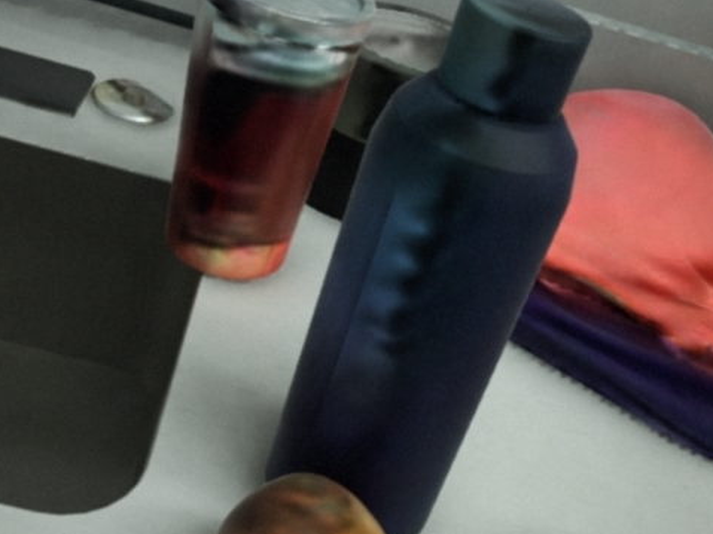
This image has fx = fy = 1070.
Of the dark red cup located at (x=212, y=206) and the pink cloth located at (x=625, y=217), the one sitting further away is the pink cloth.
For the dark blue bottle located at (x=441, y=170) versus the spot at pixel (x=20, y=17), closer to the camera is the dark blue bottle located at (x=441, y=170).
The image puts the spot at pixel (x=219, y=327) at a depth of 526 mm.
From the lens, the spot at pixel (x=630, y=348) is about 571 mm away.
Of the spot at pixel (x=503, y=500) and the spot at pixel (x=148, y=34), nearest the camera position is the spot at pixel (x=503, y=500).
The segment joining the dark blue bottle located at (x=441, y=170) and the pink cloth located at (x=625, y=217) has a length of 347 mm.
